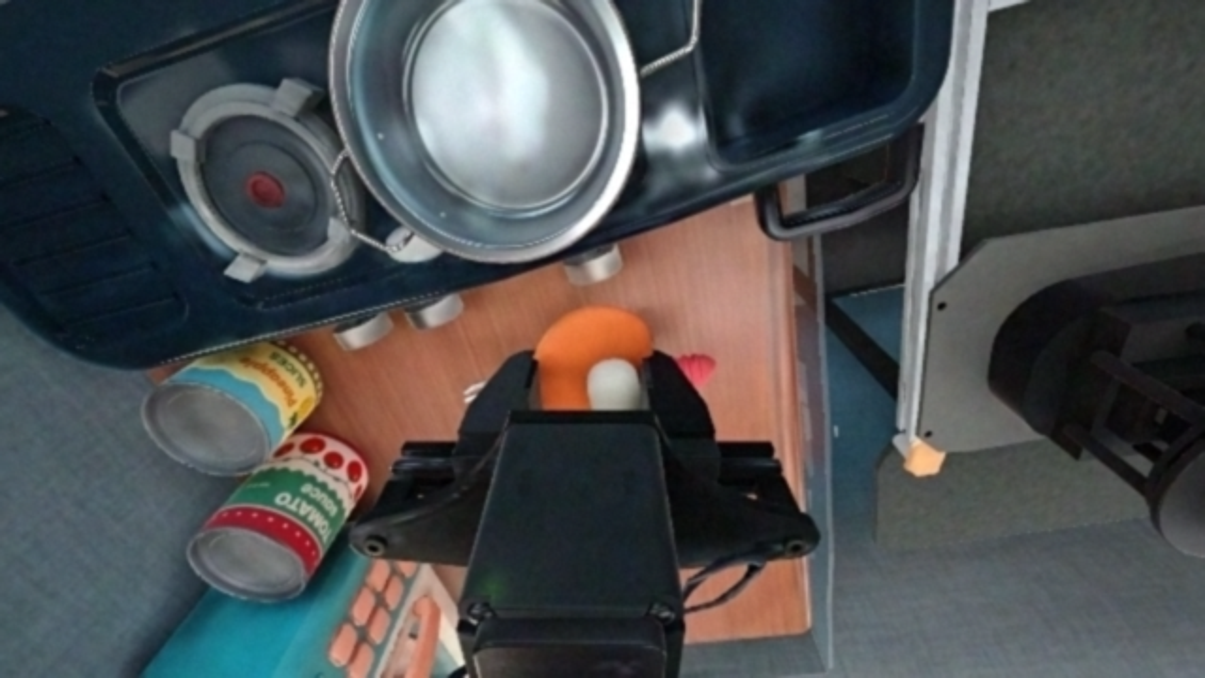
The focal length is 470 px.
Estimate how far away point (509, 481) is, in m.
0.073
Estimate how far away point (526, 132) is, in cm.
18.2
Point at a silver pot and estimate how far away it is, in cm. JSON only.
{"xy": [548, 104], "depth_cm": 17.7}
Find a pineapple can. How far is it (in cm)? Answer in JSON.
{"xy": [228, 413], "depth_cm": 25.0}
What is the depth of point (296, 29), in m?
0.177
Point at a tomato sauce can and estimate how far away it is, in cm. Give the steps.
Location: (319, 468)
Edges: (245, 480), (323, 554)
Apparent size = √((323 − 245)² + (554 − 480)²) = 108 px
Actual size ≈ 6.5 cm
Distance = focal length × actual size ÷ apparent size = 470 × 6.5 ÷ 108 = 28.3 cm
